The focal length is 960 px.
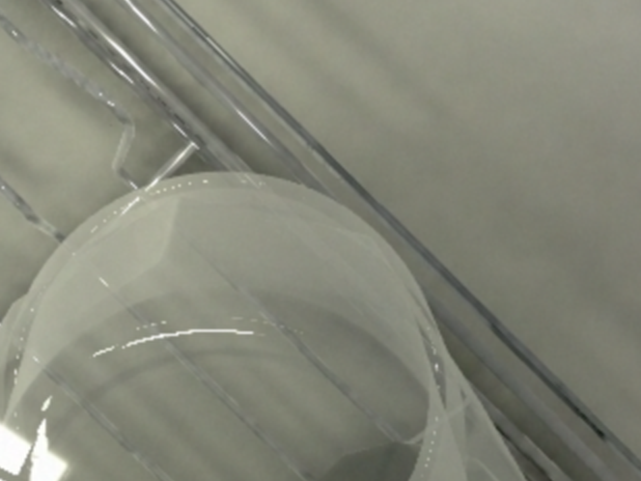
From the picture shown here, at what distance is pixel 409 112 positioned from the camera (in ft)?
1.096

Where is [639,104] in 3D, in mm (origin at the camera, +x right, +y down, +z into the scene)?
(110, -48, 346)

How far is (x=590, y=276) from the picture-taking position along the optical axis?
1.142 feet

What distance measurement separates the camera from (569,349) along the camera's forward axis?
34.9cm

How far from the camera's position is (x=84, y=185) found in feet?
1.049

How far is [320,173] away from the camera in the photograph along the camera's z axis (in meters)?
0.331

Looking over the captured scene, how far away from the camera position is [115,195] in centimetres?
32.2

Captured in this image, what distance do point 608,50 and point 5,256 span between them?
0.720ft

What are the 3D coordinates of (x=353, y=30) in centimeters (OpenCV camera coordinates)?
(1.1, -7.2, 32.9)

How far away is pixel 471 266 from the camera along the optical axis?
1.121 ft

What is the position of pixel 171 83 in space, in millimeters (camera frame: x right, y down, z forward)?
(-51, -53, 321)

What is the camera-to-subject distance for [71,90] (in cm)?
31.7

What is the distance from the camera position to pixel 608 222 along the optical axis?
347 mm
